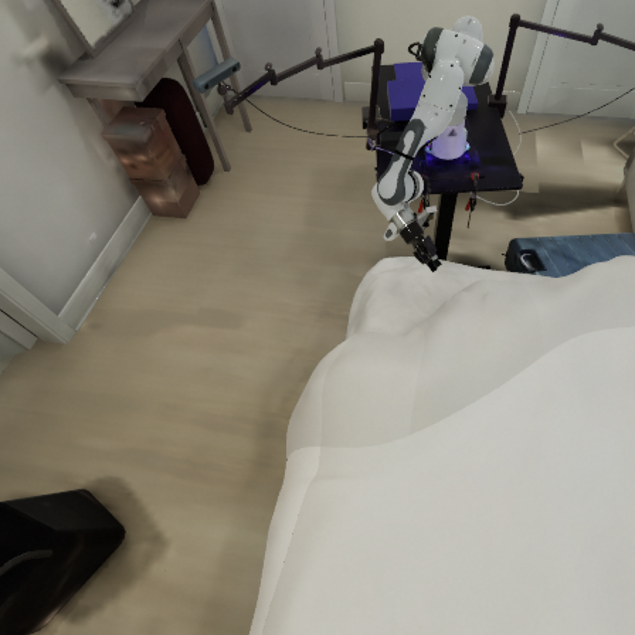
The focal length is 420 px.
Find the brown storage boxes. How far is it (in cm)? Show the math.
Position in the image: (150, 170)
Edge pixels: (130, 177), (179, 147)
Size in the image = √((179 − 130)² + (177 − 147)²) = 57 px
Real size ≈ 34.4 cm
Depth = focal length × real size / size in the image = 420 × 34.4 / 57 = 253.5 cm
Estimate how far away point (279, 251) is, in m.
2.638
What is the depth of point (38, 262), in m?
2.106
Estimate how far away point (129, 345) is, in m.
2.309
